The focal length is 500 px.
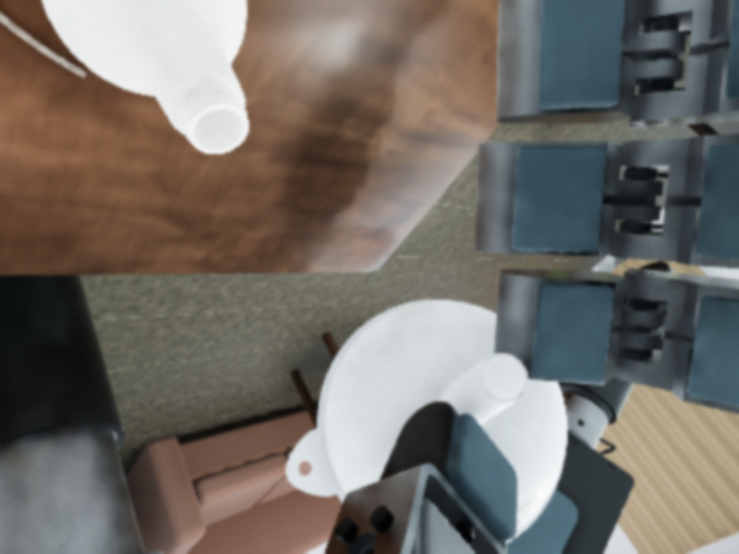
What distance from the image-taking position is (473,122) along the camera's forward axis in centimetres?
56.4

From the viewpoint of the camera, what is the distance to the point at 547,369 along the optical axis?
11.2 cm

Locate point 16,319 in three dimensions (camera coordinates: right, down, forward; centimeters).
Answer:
(-33.7, 4.1, 48.9)

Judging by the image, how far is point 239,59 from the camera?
370mm

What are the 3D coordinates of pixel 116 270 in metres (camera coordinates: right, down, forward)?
(-0.240, -0.006, 0.483)

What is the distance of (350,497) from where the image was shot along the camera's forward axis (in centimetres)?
9.7

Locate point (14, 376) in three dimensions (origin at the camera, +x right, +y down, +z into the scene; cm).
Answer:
(-31.5, 8.9, 45.6)

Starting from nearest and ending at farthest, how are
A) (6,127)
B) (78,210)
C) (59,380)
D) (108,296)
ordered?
(6,127), (78,210), (59,380), (108,296)

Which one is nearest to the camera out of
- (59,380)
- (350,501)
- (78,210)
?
(350,501)

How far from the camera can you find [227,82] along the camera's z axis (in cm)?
20.1

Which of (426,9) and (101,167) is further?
(426,9)

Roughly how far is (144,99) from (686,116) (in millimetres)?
356

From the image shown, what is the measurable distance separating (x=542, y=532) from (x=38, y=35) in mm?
438

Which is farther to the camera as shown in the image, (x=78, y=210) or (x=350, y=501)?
(x=78, y=210)

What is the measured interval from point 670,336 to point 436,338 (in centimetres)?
5.9

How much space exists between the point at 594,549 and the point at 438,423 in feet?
0.963

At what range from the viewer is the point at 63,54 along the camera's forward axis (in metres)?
0.313

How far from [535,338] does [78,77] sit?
0.343 meters

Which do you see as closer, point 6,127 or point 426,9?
point 6,127

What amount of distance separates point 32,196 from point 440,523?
16.00 inches

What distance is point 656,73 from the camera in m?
0.103

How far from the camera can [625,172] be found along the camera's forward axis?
4.44 inches

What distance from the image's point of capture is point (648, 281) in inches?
4.51
